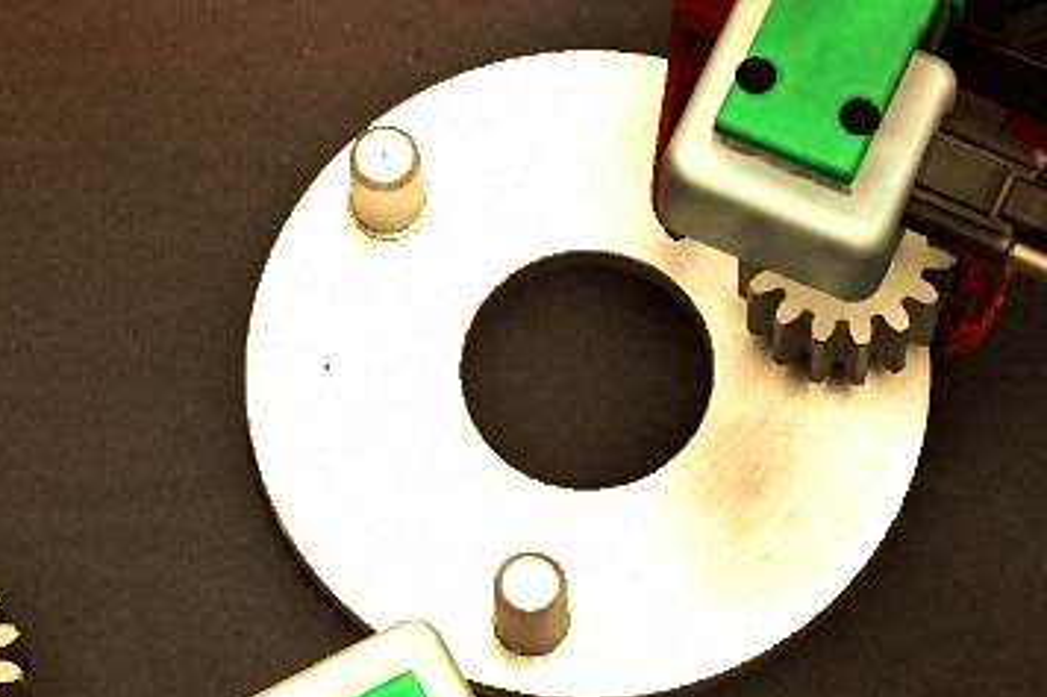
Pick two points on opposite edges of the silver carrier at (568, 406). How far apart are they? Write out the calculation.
True size ≈ 13.3 cm
Edge pixels: (338, 153), (788, 648)
Size in the image = √((788 − 338)² + (648 − 153)²) = 669 px
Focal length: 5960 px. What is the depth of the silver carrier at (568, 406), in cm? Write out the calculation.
Distance from the camera = focal length × true size / size in the image = 5960 × 13.3 / 669 = 118.5 cm
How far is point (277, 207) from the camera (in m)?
1.22
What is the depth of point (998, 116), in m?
1.21
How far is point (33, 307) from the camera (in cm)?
121.4
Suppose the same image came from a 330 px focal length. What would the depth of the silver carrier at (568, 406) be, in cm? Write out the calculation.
Distance from the camera = focal length × true size / size in the image = 330 × 13.3 / 669 = 6.6 cm
